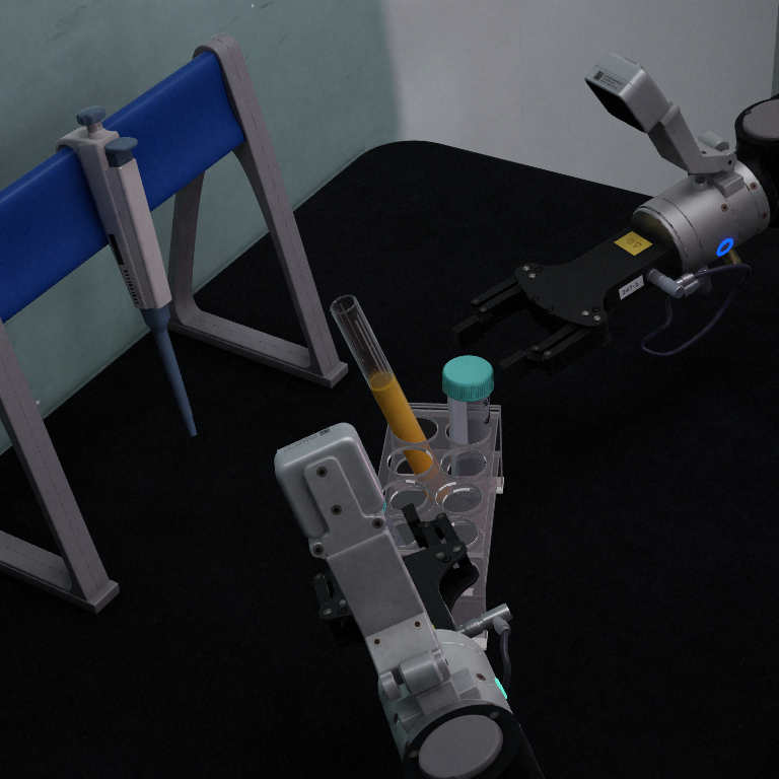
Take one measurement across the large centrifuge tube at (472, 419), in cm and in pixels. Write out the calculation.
True span ≈ 2.8 cm
Edge pixels: (448, 420), (489, 419)
Apparent span = √((489 − 448)² + (420 − 419)²) = 41 px
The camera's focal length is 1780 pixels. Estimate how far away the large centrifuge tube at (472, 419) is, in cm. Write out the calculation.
Distance = focal length × true span / apparent span = 1780 × 2.8 / 41 = 121.6 cm
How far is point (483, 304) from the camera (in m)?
1.199
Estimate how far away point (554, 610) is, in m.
1.158
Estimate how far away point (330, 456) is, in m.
0.820
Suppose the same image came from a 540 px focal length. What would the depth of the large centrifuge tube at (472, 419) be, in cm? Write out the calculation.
Distance = focal length × true span / apparent span = 540 × 2.8 / 41 = 36.9 cm
